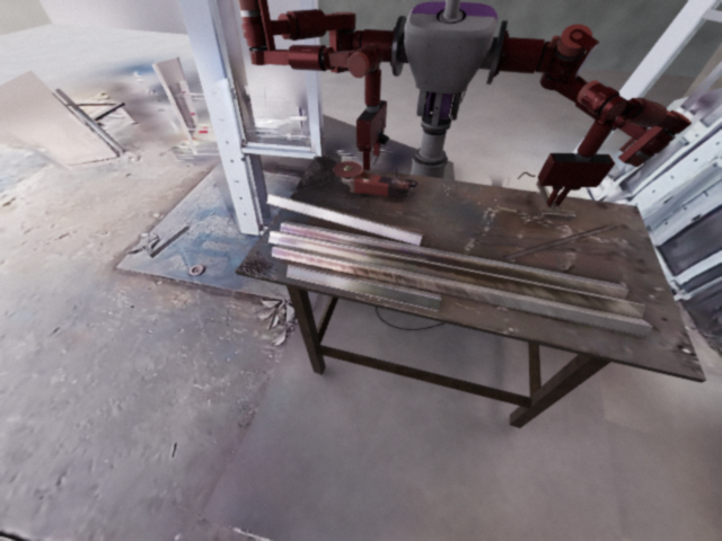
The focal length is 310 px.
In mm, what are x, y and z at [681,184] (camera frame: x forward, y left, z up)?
(1812, -1881, 506)

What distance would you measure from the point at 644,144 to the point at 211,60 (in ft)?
5.941

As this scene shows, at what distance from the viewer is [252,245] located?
208.9cm

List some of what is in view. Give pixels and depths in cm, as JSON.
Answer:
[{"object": "steel angle strip", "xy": [454, 272], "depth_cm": 85.5}]

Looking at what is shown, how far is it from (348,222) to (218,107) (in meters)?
1.185

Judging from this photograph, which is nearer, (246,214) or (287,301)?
(287,301)

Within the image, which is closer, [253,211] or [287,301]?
[287,301]

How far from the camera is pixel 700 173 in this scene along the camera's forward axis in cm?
175.4

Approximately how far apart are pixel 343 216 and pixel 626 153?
92.8 cm

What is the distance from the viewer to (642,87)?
201.6 centimetres

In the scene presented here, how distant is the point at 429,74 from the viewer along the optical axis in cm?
108.1

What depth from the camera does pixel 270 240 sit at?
968 mm

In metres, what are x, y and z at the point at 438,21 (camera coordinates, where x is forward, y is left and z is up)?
(0.971, -0.243, 0.781)

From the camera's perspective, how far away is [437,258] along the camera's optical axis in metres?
0.906

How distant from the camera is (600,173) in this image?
0.872 metres

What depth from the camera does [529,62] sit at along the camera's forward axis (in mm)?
992

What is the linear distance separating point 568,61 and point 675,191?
1536mm

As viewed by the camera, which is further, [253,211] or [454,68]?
[253,211]
